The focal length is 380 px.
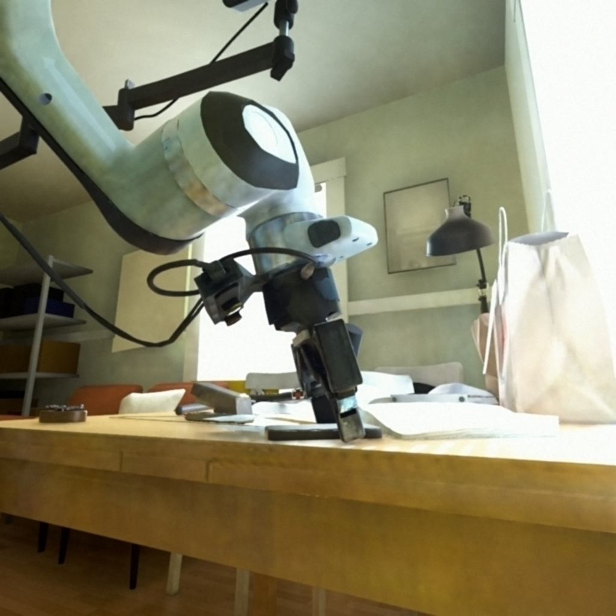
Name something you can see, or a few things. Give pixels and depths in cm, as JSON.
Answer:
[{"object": "thumb piano", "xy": [81, 414], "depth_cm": 59.2}, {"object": "paper bag", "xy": [574, 331], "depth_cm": 55.9}, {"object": "dark grey rounded slab", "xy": [281, 434], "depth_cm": 33.9}, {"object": "black lamp", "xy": [466, 236], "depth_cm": 110.5}]

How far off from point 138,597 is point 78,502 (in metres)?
1.490

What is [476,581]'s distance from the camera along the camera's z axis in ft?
0.827

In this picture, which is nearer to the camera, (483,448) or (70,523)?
(483,448)

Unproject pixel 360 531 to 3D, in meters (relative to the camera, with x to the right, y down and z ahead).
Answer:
(0.041, 0.172, 0.291)

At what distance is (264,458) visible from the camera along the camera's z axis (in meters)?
0.325

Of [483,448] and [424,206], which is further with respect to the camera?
[424,206]

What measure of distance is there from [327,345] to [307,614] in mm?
1536

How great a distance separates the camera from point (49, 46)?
295 millimetres

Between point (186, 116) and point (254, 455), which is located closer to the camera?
point (186, 116)

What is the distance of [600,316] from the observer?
539mm

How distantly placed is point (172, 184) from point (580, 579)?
1.290ft

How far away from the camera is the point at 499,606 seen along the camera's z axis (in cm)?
24.4

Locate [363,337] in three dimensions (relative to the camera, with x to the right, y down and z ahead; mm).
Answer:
(293, 153, 1987)

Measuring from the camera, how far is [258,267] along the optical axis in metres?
0.377

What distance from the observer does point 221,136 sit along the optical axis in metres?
0.287

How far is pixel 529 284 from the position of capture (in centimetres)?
60.1
